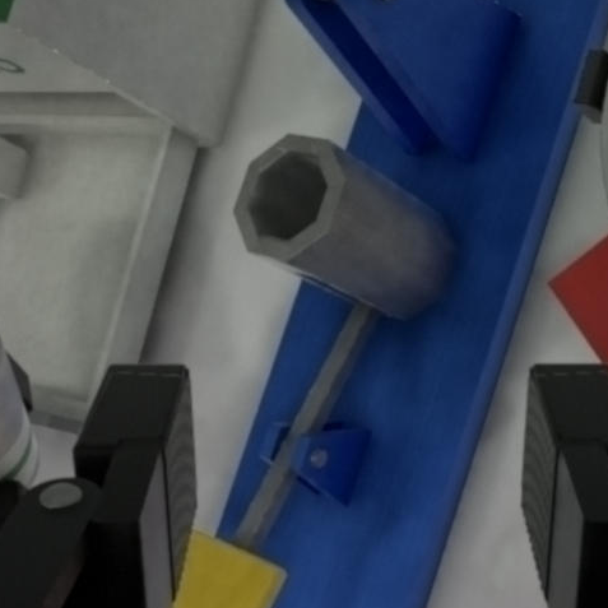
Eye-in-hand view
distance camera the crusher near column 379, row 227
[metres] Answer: 0.321 m.
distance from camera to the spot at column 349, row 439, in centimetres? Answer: 34.7 cm.
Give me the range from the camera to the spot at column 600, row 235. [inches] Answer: 13.4 in.
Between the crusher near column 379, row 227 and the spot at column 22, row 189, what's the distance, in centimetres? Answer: 21.7 cm.
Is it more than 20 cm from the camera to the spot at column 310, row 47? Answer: Yes.
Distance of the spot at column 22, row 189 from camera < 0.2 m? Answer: No.
